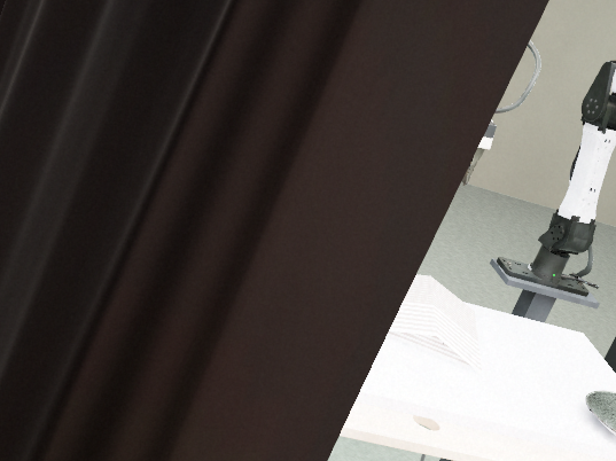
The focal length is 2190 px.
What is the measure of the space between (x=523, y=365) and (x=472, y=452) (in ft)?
1.446

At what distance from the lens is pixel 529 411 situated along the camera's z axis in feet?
12.601

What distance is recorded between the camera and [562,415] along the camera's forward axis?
152.96 inches

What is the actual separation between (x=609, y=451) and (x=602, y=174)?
2.441ft

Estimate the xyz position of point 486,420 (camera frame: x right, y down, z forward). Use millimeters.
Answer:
(305, 324, 3725)

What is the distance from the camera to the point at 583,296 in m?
4.474

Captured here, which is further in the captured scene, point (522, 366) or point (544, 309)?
point (544, 309)

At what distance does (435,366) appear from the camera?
12.640ft

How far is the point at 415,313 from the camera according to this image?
3.970 metres

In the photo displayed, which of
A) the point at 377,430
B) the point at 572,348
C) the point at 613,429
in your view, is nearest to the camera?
the point at 377,430

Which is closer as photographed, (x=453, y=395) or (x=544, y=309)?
(x=453, y=395)

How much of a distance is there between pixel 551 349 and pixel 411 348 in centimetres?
40.3

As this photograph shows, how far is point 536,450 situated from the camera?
3.750 metres

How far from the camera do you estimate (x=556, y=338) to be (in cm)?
423.9

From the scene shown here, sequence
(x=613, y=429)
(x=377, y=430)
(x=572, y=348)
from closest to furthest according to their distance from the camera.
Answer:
1. (x=377, y=430)
2. (x=613, y=429)
3. (x=572, y=348)

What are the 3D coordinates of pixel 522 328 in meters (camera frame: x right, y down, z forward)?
(0.414, 0.189, 4.213)

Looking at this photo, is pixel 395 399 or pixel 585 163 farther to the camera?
pixel 585 163

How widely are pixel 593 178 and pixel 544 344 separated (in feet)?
1.291

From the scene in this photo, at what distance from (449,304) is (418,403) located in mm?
463

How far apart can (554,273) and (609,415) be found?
54.5 cm

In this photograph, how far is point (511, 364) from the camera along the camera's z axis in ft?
13.169

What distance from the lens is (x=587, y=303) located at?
14.642 ft

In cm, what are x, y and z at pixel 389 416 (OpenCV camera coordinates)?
(13.5, 30.9, 362.6)
